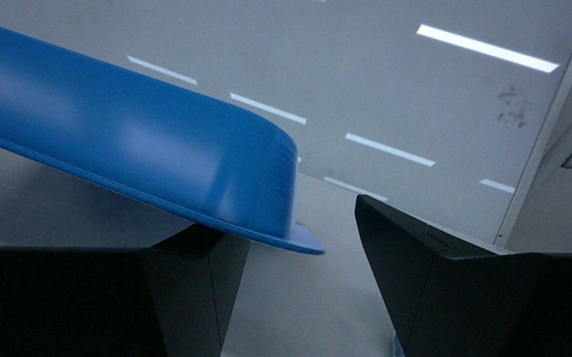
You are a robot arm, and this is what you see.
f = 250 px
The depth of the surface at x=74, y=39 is 51 cm.
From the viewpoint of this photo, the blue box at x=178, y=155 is 7 cm away.
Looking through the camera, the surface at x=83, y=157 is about 7 cm away.
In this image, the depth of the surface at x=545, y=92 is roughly 41 cm.
